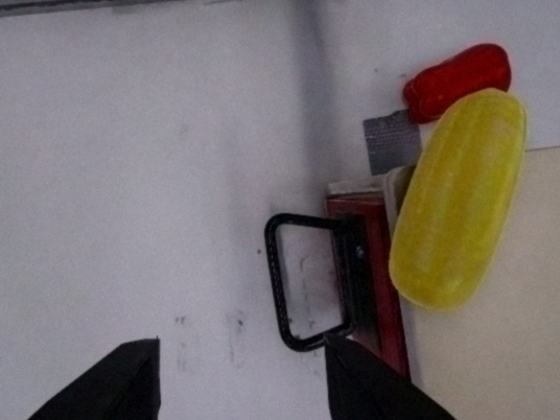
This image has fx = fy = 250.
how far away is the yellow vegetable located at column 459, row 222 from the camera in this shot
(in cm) Around 10.0 cm.
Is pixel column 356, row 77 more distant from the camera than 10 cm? Yep.
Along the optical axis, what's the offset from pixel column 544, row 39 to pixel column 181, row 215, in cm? Around -5.1 cm.
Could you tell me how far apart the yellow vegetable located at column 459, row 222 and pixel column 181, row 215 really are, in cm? Around 19.0 cm.
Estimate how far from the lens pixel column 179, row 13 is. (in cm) Around 20.2 cm.
